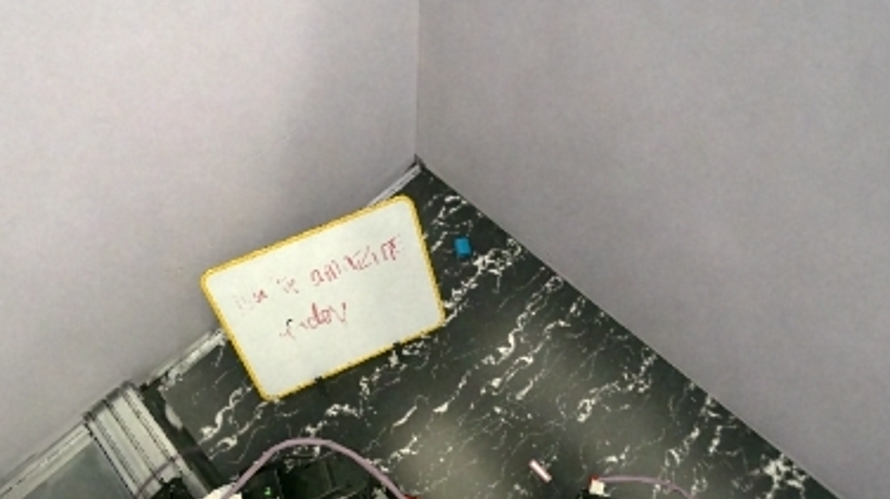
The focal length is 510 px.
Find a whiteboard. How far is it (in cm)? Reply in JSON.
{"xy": [382, 266], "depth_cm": 86.4}
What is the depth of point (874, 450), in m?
0.713
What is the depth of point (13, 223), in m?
0.571
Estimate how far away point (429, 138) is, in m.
1.056
